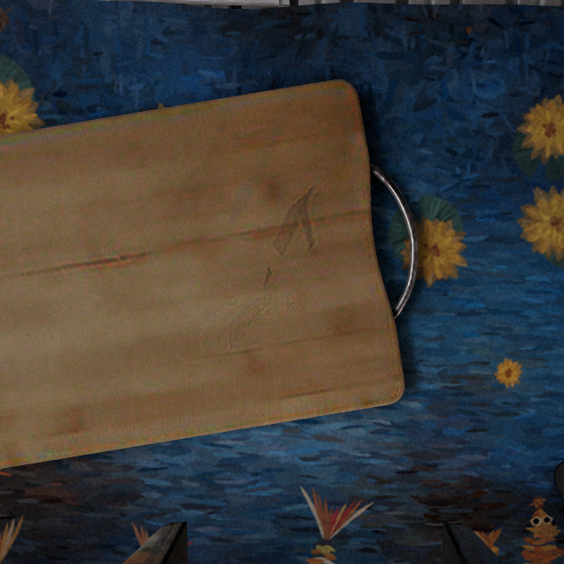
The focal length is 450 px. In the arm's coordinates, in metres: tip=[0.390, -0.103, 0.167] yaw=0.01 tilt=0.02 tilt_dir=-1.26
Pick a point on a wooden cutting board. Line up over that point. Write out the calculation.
Wooden cutting board: pixel (198, 265)
Where the gripper would land: (318, 402)
Offset right in the image ≈ -0.084 m
Offset up in the image ≈ 0.100 m
Image right, in the arm's axes = (cos(yaw), sin(yaw)) = (cos(0.01), sin(0.01)) = (1.000, 0.010)
Image up, in the arm's axes = (-sin(yaw), cos(yaw)) = (-0.010, 1.000)
Move = offset right · image right + offset up · image up = -0.084 · (1.000, 0.010) + 0.100 · (-0.010, 1.000) = (-0.085, 0.099) m
Goal = tip + move = (0.390, -0.103) + (-0.085, 0.099) = (0.305, -0.004) m
Distance to move = √((-0.085)² + 0.099²) = 0.130 m
Lined up before the move (within 0.02 m)? 0.130 ≥ 0.02, so no
